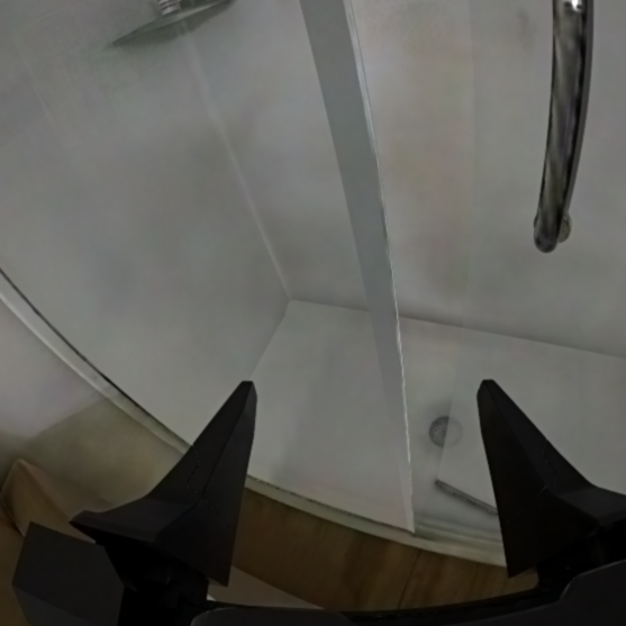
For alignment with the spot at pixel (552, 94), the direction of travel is right.
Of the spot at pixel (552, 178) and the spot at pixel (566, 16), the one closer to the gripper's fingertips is the spot at pixel (552, 178).
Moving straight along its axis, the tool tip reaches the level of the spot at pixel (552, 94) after 11.4 cm.
